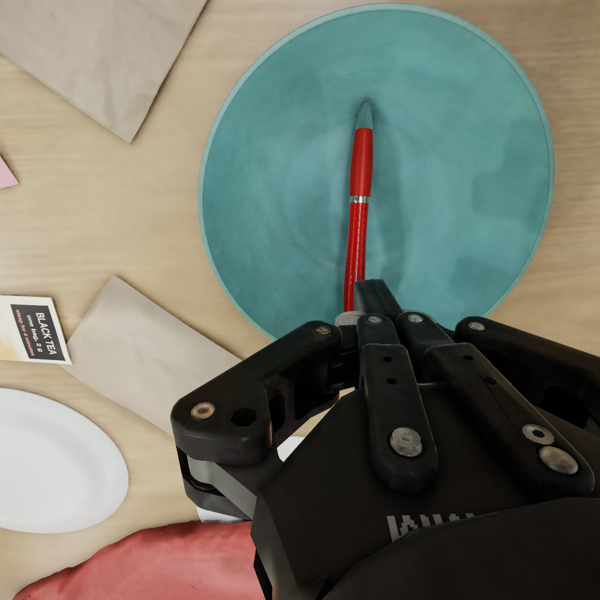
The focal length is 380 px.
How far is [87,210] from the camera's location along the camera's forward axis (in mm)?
244

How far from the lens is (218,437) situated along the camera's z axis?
8.0cm

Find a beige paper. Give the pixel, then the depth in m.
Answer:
(172,359), 0.295 m

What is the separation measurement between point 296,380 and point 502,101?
16.5 centimetres

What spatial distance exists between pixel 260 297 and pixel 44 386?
0.214 m

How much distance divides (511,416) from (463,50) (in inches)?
6.42

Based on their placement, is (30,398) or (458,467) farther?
(30,398)

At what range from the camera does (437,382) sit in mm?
99

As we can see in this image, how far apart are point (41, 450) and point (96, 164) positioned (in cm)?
25.1

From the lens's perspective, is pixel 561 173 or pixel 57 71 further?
pixel 561 173

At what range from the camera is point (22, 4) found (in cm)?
19.3

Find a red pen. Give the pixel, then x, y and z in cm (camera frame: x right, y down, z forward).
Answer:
(363,159), at (3.5, -7.9, 21.2)

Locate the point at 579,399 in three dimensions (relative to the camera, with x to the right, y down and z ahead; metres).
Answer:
(0.081, 0.029, 0.110)

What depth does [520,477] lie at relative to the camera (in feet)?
0.224

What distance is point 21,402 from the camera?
309 mm

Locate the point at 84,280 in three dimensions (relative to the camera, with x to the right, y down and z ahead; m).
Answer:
(-0.153, -0.014, 0.266)

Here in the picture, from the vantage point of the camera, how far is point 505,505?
65 mm

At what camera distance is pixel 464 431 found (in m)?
0.081

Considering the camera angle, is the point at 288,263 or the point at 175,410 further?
the point at 288,263
